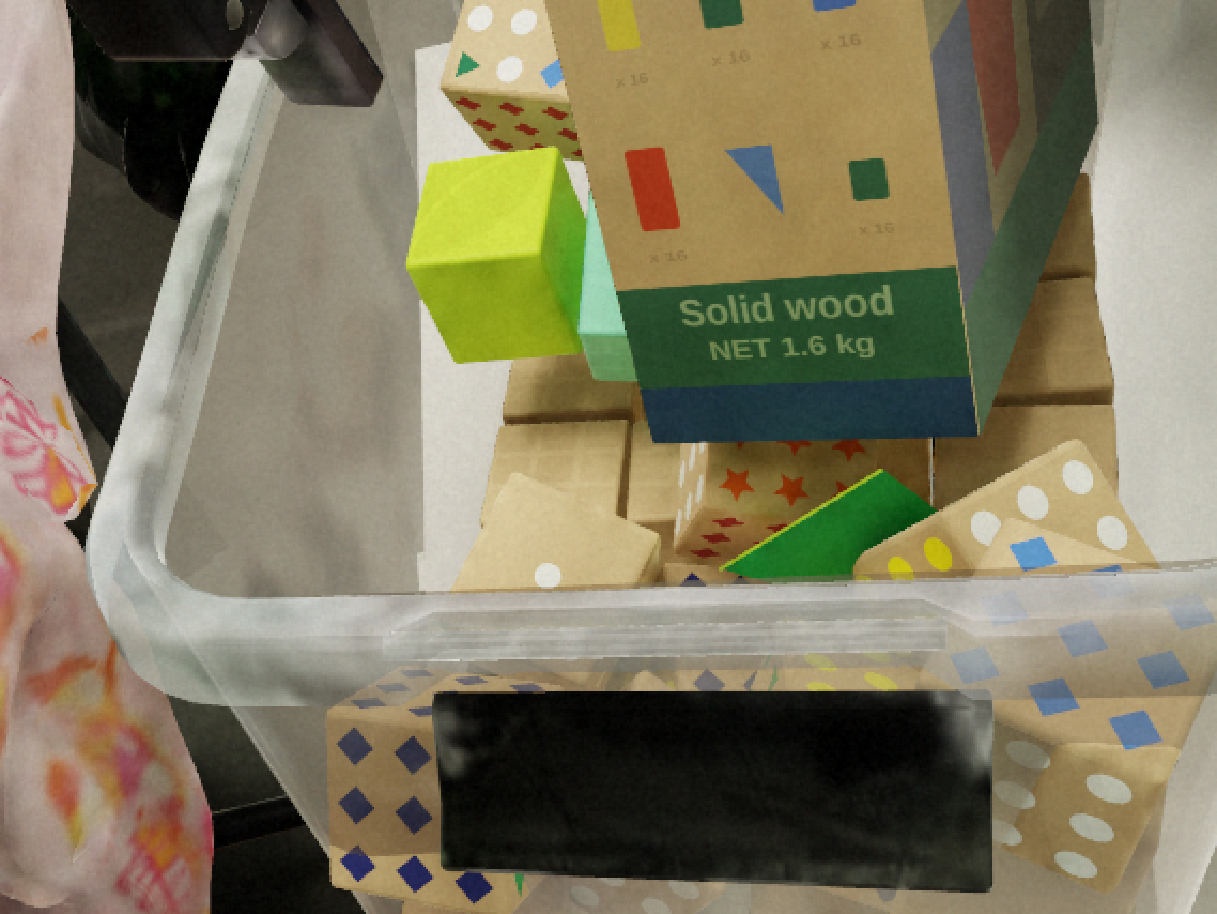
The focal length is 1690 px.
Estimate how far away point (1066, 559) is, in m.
0.396
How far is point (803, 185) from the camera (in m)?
0.451
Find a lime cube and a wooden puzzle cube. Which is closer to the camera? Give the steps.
Lime cube: at (518, 292), depth: about 61.5 cm
Wooden puzzle cube: at (1096, 797), depth: about 37.6 cm
Depths: 37.6 < 61.5
Answer: wooden puzzle cube
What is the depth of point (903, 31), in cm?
41.5
